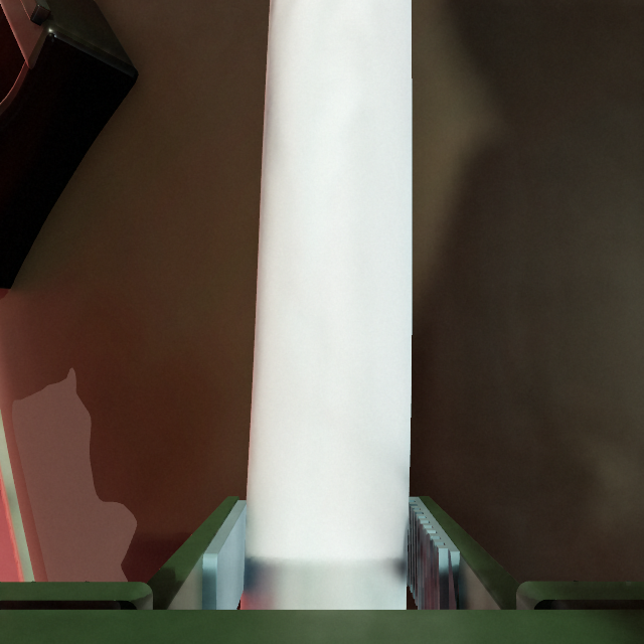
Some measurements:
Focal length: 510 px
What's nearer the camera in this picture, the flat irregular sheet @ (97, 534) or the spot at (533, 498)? the spot at (533, 498)
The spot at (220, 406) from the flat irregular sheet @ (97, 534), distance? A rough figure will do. ~11 cm
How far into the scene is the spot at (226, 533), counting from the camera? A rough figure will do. ~12 cm
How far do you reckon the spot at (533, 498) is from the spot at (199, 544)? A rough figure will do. ~11 cm
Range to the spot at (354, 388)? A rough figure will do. ~13 cm
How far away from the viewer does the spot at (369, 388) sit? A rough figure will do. ~14 cm
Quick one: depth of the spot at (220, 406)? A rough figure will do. ~24 cm
